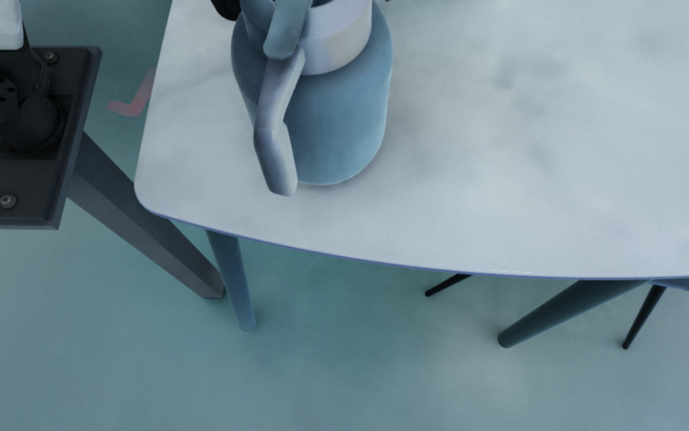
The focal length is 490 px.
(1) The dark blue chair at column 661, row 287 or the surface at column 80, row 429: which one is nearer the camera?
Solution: the dark blue chair at column 661, row 287
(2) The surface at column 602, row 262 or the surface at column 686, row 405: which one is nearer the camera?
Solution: the surface at column 602, row 262
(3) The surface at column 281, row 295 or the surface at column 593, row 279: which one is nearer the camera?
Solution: the surface at column 593, row 279
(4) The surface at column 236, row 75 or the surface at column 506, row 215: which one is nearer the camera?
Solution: the surface at column 236, row 75
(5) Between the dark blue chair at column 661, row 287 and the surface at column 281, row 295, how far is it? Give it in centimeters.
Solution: 81.6 centimetres
